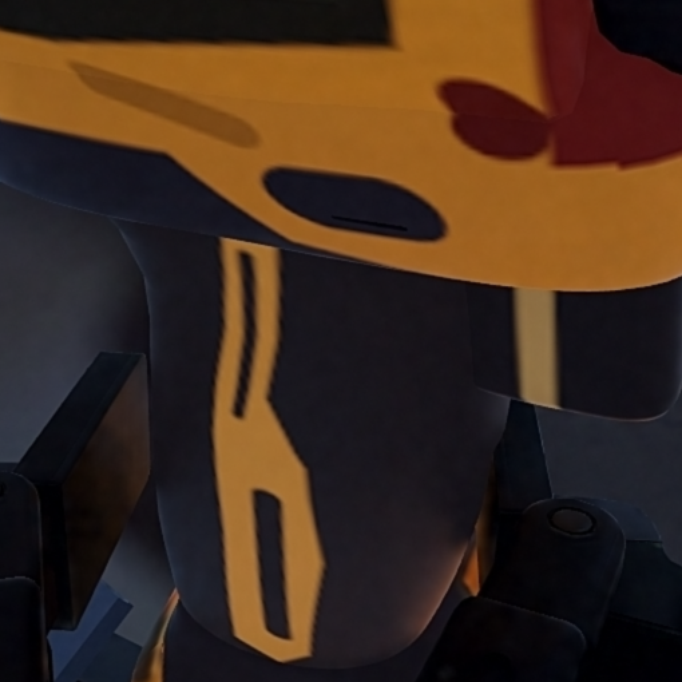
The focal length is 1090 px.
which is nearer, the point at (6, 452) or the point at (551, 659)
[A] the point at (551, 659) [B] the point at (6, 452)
[A]
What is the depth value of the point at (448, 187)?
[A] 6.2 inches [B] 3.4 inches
[B]
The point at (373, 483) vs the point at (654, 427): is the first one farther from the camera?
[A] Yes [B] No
[B]
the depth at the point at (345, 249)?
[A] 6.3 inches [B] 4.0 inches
[B]
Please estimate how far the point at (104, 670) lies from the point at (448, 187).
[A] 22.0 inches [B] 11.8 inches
[A]
